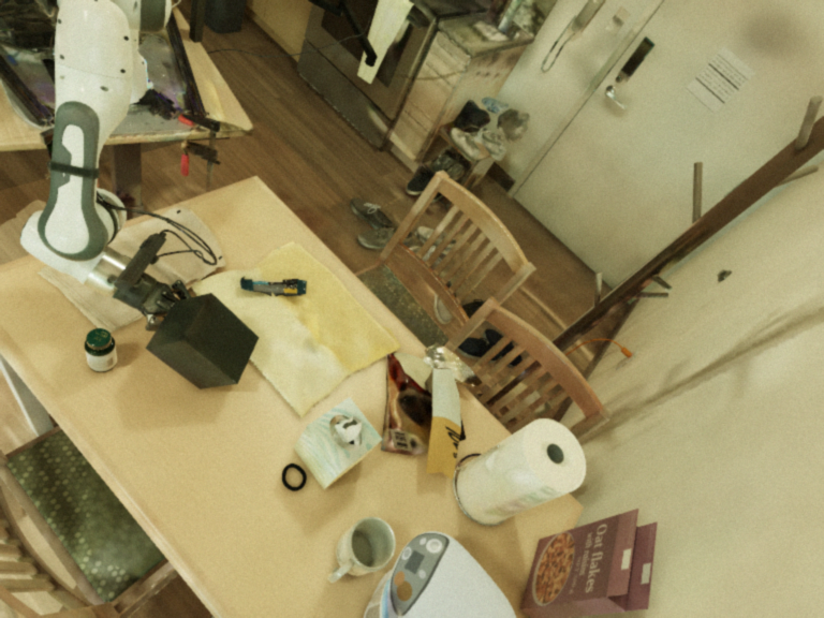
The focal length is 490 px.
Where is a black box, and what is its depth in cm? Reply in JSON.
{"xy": [195, 334], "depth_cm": 92.7}
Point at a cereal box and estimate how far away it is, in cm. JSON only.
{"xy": [623, 563], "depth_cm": 87.3}
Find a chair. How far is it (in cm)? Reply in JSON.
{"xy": [393, 296], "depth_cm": 184.6}
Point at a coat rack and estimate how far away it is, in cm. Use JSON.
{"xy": [788, 171], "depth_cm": 111.9}
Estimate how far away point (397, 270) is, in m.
2.553
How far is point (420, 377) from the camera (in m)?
1.251
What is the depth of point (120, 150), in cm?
144.5
